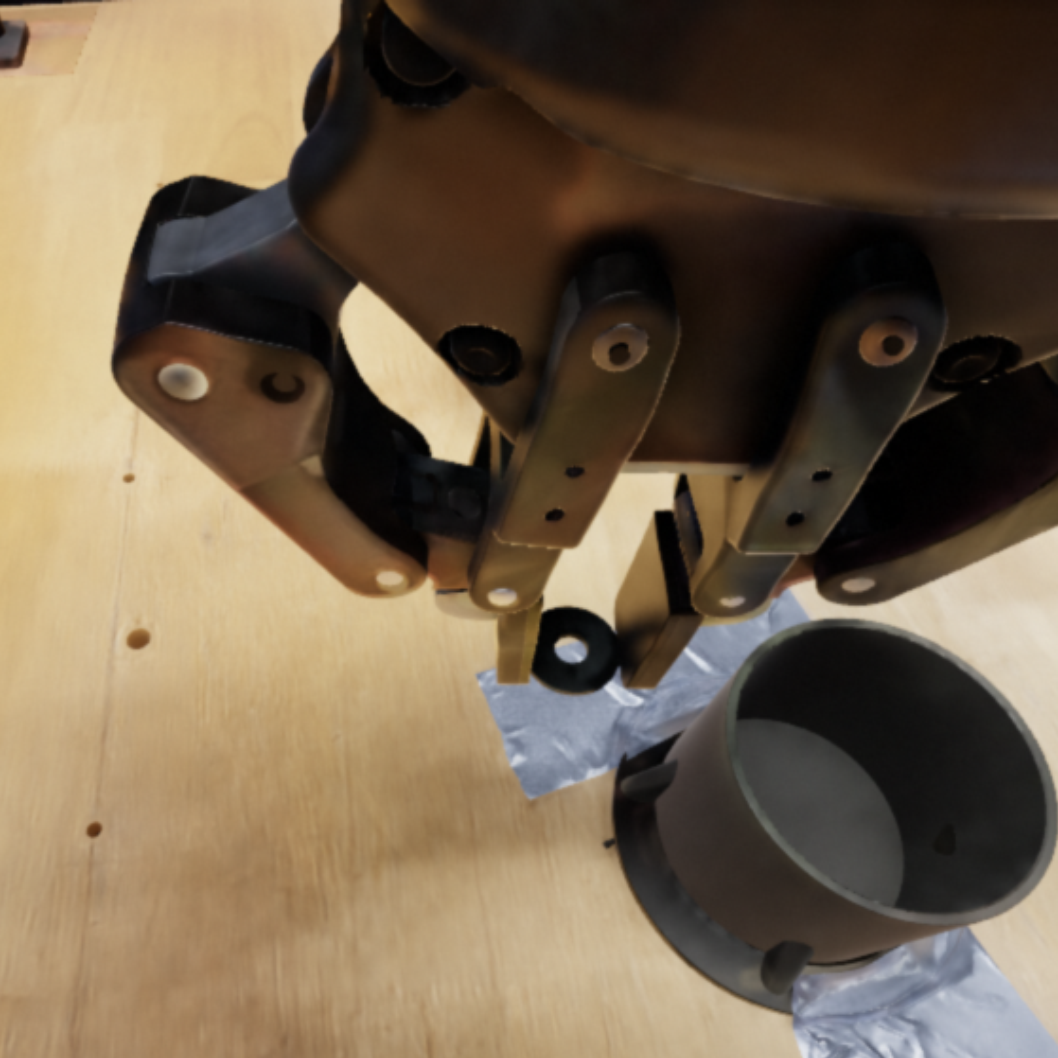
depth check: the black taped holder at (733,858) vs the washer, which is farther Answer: The black taped holder.
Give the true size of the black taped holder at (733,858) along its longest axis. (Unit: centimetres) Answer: 11.4cm.
